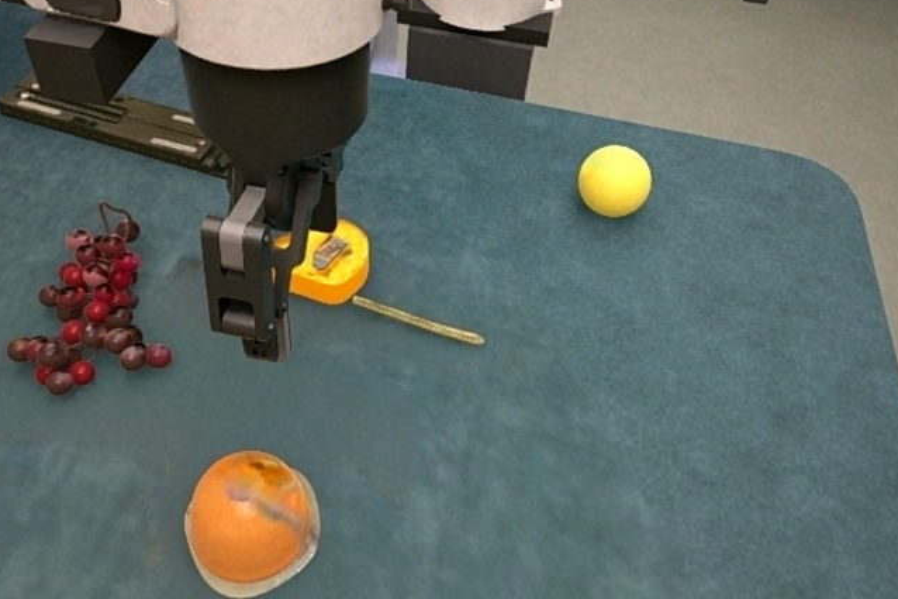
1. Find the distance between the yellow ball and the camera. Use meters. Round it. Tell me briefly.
Somewhere near 0.67 meters.
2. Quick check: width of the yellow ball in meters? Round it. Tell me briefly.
Around 0.06 meters across.
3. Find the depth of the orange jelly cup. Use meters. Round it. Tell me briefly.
Roughly 0.44 meters.
